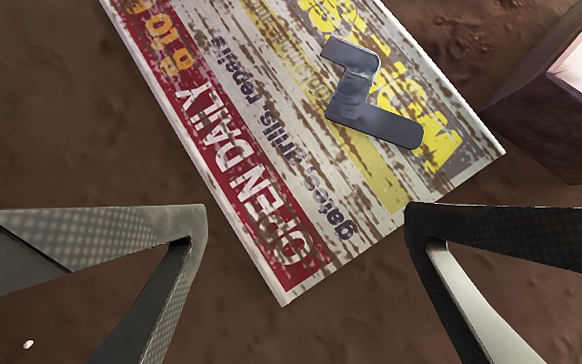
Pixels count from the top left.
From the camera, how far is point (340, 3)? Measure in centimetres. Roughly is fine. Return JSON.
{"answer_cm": 30}
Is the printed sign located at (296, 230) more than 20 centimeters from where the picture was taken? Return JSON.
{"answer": true}
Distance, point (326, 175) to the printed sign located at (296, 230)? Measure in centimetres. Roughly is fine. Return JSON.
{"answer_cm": 7}
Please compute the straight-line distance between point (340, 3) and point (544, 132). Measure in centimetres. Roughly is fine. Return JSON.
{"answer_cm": 27}
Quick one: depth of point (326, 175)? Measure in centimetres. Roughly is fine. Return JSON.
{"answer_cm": 25}
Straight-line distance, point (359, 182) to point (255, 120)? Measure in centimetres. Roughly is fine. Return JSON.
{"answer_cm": 14}
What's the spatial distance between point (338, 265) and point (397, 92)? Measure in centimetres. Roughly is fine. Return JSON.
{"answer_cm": 21}
